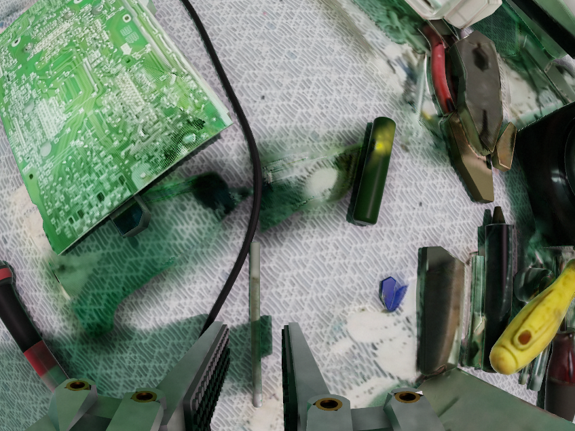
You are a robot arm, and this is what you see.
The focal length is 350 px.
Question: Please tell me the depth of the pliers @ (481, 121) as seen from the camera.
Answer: around 186 mm

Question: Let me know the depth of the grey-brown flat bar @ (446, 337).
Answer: around 183 mm

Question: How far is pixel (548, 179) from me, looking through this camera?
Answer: around 185 mm

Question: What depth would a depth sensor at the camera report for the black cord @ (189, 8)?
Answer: around 193 mm

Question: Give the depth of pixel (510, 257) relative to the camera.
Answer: around 183 mm

